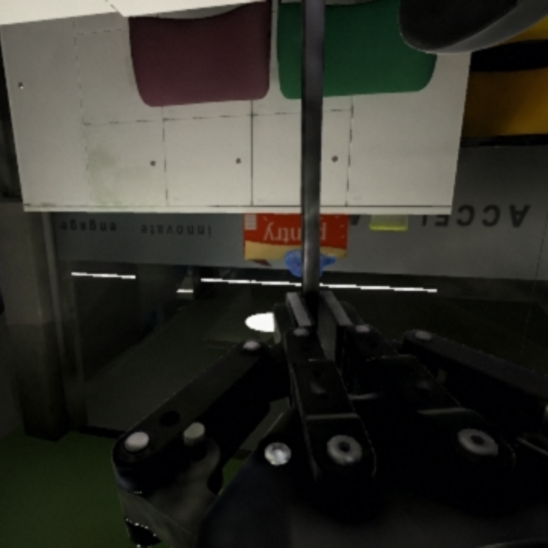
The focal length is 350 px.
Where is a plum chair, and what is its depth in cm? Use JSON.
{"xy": [238, 41], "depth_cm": 112.5}
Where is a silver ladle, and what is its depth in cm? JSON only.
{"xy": [314, 47], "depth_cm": 12.6}
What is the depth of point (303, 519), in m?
0.063
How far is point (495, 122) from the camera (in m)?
1.448
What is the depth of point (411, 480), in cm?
6.9
